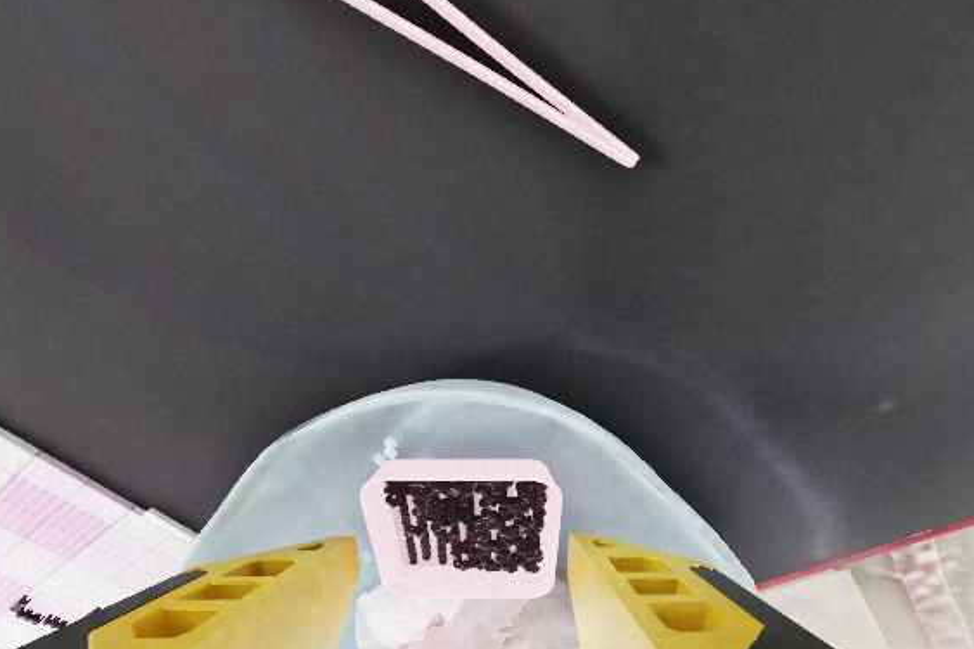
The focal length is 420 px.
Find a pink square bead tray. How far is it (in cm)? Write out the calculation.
Pixel: (379, 520)
Edges: (368, 529), (558, 529)
Size in pixels = 558 - 368 = 190 px
True size ~ 5.2 cm
Depth = focal length * true size / size in pixels = 420 * 5.2 / 190 = 11.5 cm
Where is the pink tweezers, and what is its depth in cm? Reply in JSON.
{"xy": [580, 128], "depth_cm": 6.9}
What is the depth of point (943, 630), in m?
0.164
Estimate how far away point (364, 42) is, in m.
0.070
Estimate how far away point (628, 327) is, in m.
0.097
